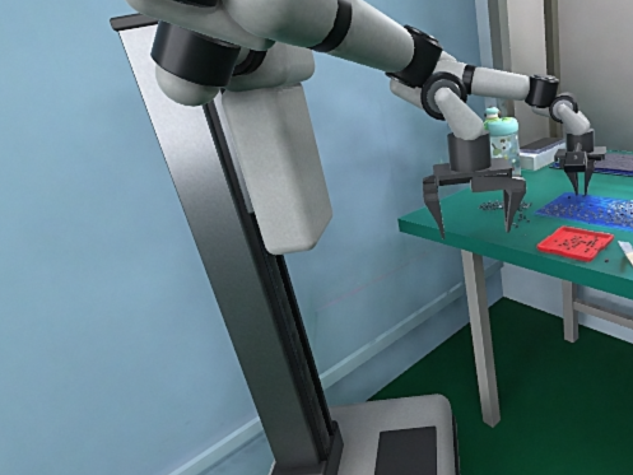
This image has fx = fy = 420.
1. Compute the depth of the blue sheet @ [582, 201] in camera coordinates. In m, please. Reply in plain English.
It's about 0.815 m away.
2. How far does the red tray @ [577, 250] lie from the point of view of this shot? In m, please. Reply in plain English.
It's roughly 0.642 m from the lens.
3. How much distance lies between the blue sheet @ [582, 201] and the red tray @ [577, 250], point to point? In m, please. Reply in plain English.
About 0.245 m, straight-line.
